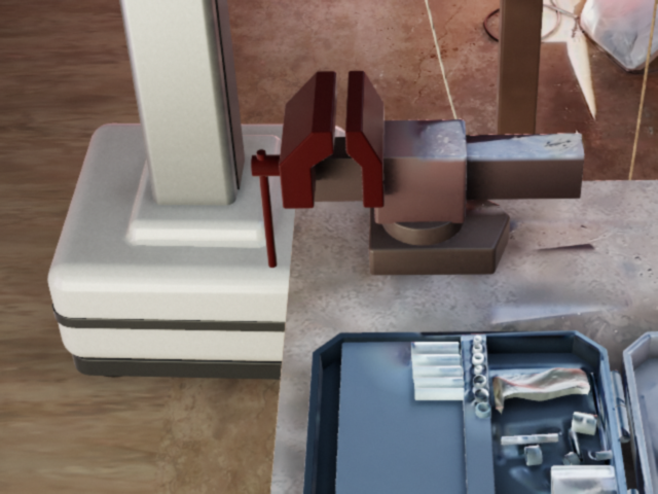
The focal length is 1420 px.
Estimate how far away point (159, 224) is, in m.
2.672
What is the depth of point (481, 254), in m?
2.077
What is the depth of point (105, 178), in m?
2.839
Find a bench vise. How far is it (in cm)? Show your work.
Location: (465, 234)
Edge pixels: (250, 164), (580, 189)
Size in the image = sqrt((580 - 250)^2 + (189 - 164)^2) = 331 px
Physical size: about 48.2 cm
Distance = focal length * physical size / size in the image = 1420 * 48.2 / 331 = 206.8 cm
